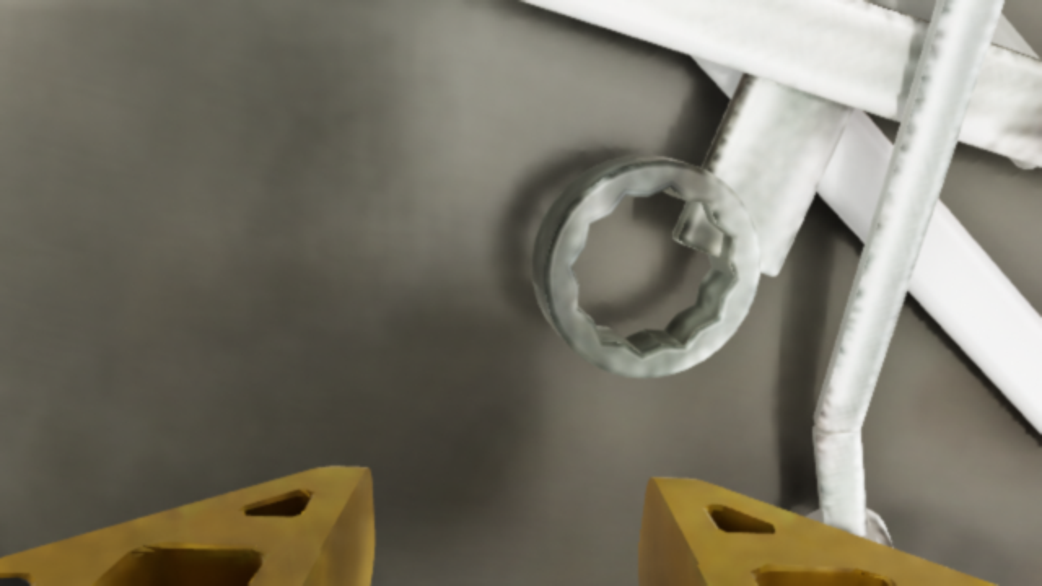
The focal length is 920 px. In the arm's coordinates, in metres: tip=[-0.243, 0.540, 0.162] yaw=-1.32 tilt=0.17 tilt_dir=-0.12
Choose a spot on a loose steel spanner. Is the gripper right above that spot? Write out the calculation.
Loose steel spanner: at (757, 124)
Where the gripper would land: (481, 241)
Offset right in the image ≈ 0.044 m
Offset up in the image ≈ 0.028 m
Image right, in the arm's axes = (cos(yaw), sin(yaw)) = (cos(-1.32), sin(-1.32)) = (0.248, -0.969)
Image up, in the arm's axes = (-sin(yaw), cos(yaw)) = (0.969, 0.248)
Move = offset right · image right + offset up · image up = 0.044 · (0.248, -0.969) + 0.028 · (0.969, 0.248) = (0.038, -0.036) m
Goal = tip + move = (-0.243, 0.540) + (0.038, -0.036) = (-0.205, 0.504) m
Distance to move = √(0.038² + (-0.036)²) = 0.052 m
Lined up (within 0.02 m)? 0.052 ≥ 0.02, so no
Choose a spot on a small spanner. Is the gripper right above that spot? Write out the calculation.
Small spanner: at (972, 26)
Where the gripper would land: (481, 241)
Offset right in the image ≈ 0.071 m
Offset up in the image ≈ 0.046 m
Image right, in the arm's axes = (cos(yaw), sin(yaw)) = (cos(-1.32), sin(-1.32)) = (0.248, -0.969)
Image up, in the arm's axes = (-sin(yaw), cos(yaw)) = (0.969, 0.248)
Move = offset right · image right + offset up · image up = 0.071 · (0.248, -0.969) + 0.046 · (0.969, 0.248) = (0.062, -0.057) m
Goal = tip + move = (-0.243, 0.540) + (0.062, -0.057) = (-0.181, 0.483) m
Distance to move = √(0.062² + (-0.057)²) = 0.084 m
Lined up (within 0.02 m)? 0.084 ≥ 0.02, so no
